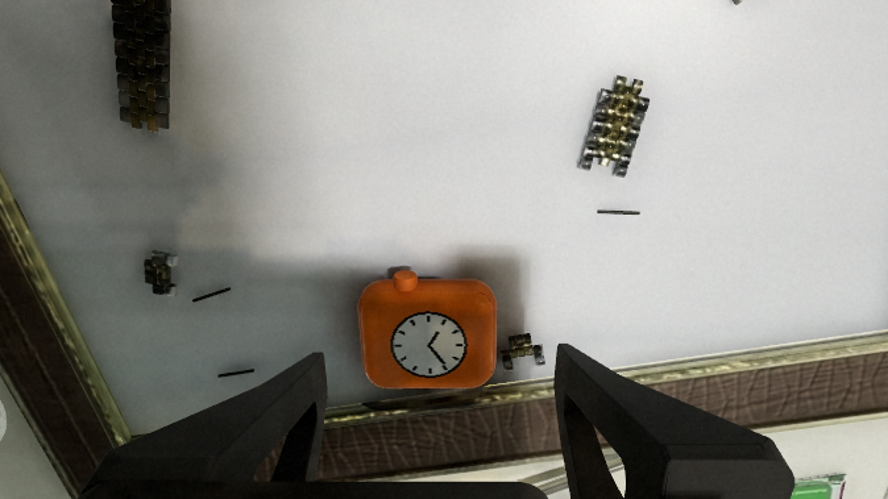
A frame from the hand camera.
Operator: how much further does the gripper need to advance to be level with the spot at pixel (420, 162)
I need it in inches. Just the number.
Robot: 1.2
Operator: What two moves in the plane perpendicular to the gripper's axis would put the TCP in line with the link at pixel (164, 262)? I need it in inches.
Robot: left: 3.2, up: 0.7
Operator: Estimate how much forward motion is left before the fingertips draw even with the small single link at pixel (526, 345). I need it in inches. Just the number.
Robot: 1.0
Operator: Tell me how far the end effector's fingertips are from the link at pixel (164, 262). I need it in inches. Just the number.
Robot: 3.5
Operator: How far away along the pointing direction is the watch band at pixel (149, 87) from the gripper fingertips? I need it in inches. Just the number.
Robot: 1.1
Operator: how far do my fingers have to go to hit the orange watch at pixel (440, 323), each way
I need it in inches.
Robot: right: 0.0, up: 0.2, forward: 0.6
